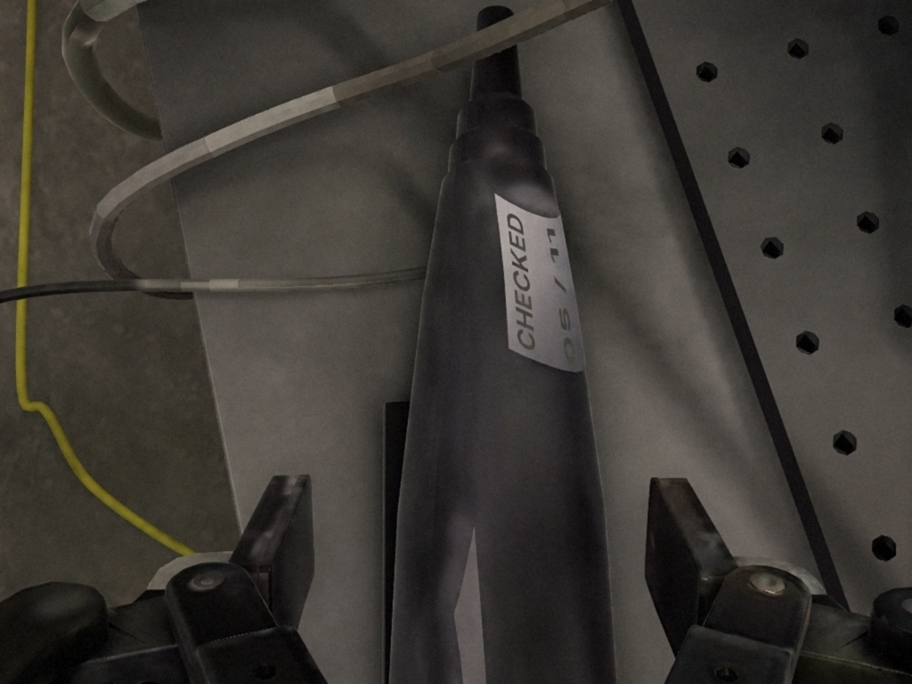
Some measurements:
**What's the along-axis gap between the gripper tips and the dark grey tapered cylinder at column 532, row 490? Round it.**
1 cm

**How much reach is still needed along the approach axis to get level with the point at column 142, row 113?
[1] 19 cm
[2] 29 cm**
[1] 19 cm

**how should u move the fingers to reach the point at column 431, row 49 (side, height, depth)
[1] left by 1 cm, down by 9 cm and forward by 11 cm
[2] left by 1 cm, up by 9 cm and forward by 11 cm**
[2] left by 1 cm, up by 9 cm and forward by 11 cm

**How far in front of the end effector tip, along its axis, is the point at column 403, row 482? Round it.**
2 cm

**My hand camera: how far up or down to the point at column 142, row 113 from my aim?
[1] up by 7 cm
[2] down by 7 cm**
[1] up by 7 cm

